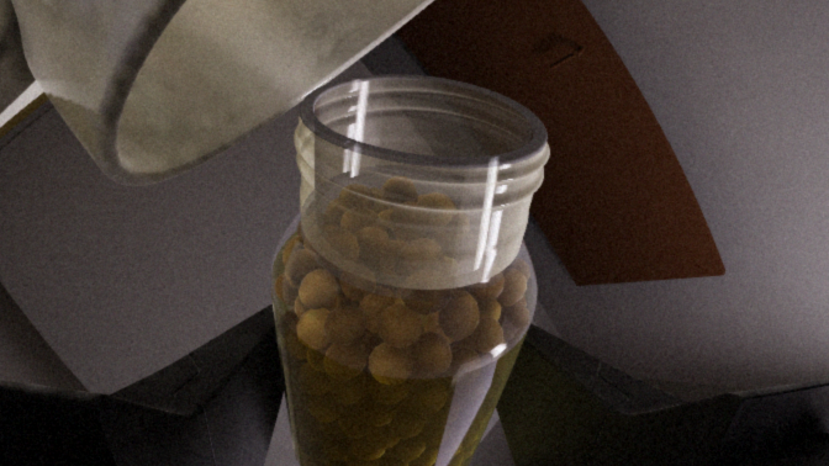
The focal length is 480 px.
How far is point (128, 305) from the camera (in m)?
1.33
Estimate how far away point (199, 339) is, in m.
1.41
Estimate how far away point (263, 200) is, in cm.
152.1
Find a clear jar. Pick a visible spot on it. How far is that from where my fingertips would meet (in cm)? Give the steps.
Where the fingertips would meet: pixel (381, 328), depth ≈ 11.2 cm
Clear jar: pixel (384, 344), depth ≈ 6.4 cm
Forward = object depth − fingertip depth = 6.4 − 11.2 = -4.8 cm
Right of the fingertips ≈ -0.1 cm
Down from the fingertips ≈ -0.3 cm
Distance = √(forward² + right² + down²) = √((-4.8)² + (-0.1)² + (-0.3)²) = 4.8 cm
